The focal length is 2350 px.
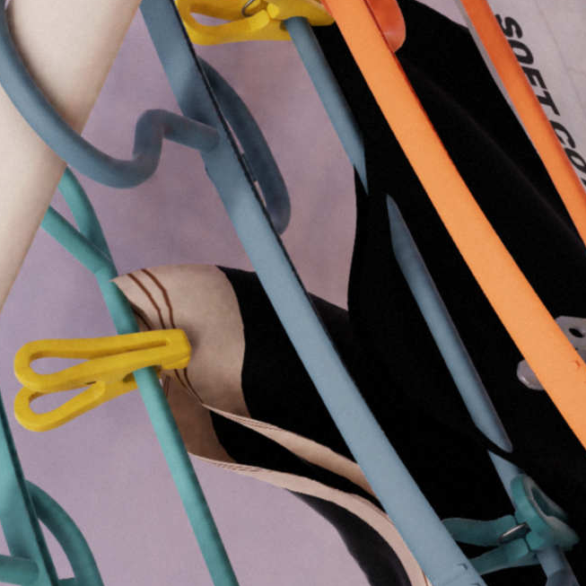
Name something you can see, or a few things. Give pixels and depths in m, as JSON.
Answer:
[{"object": "yellow clip", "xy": [106, 367], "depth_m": 0.701}, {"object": "blue-grey hanger", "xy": [220, 102], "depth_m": 0.624}, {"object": "teal clip", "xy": [514, 533], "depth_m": 0.630}]

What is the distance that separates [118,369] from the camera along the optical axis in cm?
70.4

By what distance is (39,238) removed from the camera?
2.628ft

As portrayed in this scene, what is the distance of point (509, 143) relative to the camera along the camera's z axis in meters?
0.74

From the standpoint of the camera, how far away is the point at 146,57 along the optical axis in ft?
2.66

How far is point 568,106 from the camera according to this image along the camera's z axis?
69.4 centimetres

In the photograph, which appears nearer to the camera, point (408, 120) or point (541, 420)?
point (408, 120)

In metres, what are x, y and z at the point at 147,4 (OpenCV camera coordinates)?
(-0.038, -0.076, 0.621)

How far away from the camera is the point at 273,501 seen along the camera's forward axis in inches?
36.57

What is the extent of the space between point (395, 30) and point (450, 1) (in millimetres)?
328

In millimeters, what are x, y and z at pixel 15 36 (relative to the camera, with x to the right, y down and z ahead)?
(-63, -58, 535)

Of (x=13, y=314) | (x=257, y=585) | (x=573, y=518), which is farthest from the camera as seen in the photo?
(x=257, y=585)

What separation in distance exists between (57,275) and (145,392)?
117 mm

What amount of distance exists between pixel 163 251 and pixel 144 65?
72 mm

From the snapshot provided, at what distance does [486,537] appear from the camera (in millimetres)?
625

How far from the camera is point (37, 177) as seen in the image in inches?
21.18

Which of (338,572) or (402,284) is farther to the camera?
(338,572)

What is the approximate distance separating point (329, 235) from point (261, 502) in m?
0.11
